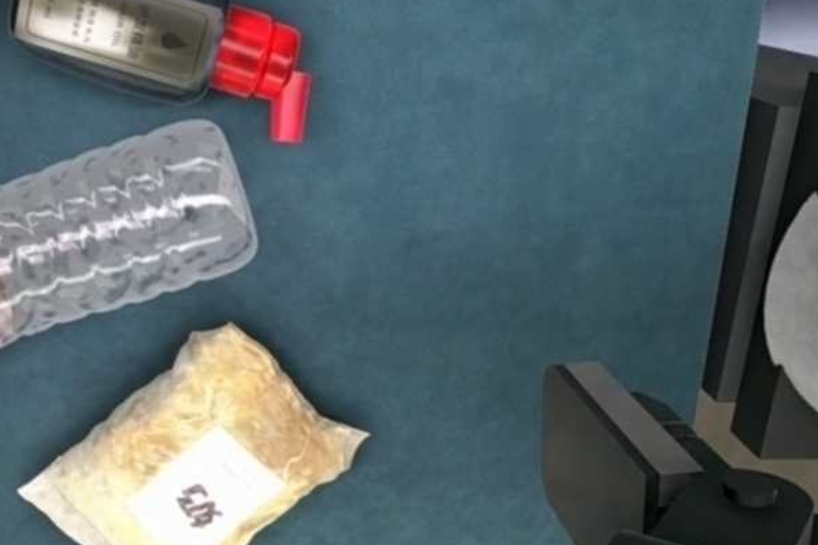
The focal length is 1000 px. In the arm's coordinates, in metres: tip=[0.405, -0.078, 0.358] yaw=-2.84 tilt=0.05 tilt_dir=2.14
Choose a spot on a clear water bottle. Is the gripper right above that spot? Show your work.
Clear water bottle: at (58, 215)
Spot straight below the gripper: (225, 114)
Error right in the image ≈ -0.062 m
Error up in the image ≈ -0.022 m
Image right, in the arm's axes = (cos(yaw), sin(yaw)) = (cos(-2.84), sin(-2.84)) = (-0.955, -0.297)
Image up, in the arm's axes = (-sin(yaw), cos(yaw)) = (0.297, -0.955)
Move = error right * image right + error up * image up = -0.062 * (-0.955, -0.297) + (-0.022) * (0.297, -0.955) = (0.053, 0.039) m
Goal = tip + move = (0.405, -0.078) + (0.053, 0.039) = (0.458, -0.039) m
Distance to move = sqrt(0.053^2 + 0.039^2) = 0.066 m
Lined up (within 0.02 m)? 0.066 >= 0.02, so no
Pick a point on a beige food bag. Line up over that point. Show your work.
Beige food bag: at (224, 388)
Spot straight below the gripper: (225, 114)
Error right in the image ≈ -0.010 m
Error up in the image ≈ -0.107 m
Image right, in the arm's axes = (cos(yaw), sin(yaw)) = (cos(-2.84), sin(-2.84)) = (-0.955, -0.297)
Image up, in the arm's axes = (-sin(yaw), cos(yaw)) = (0.297, -0.955)
Move = error right * image right + error up * image up = -0.010 * (-0.955, -0.297) + (-0.107) * (0.297, -0.955) = (-0.022, 0.105) m
Goal = tip + move = (0.405, -0.078) + (-0.022, 0.105) = (0.383, 0.027) m
Distance to move = sqrt((-0.022)^2 + 0.105^2) = 0.107 m
Lined up before the move (within 0.02 m)? 0.107 >= 0.02, so no
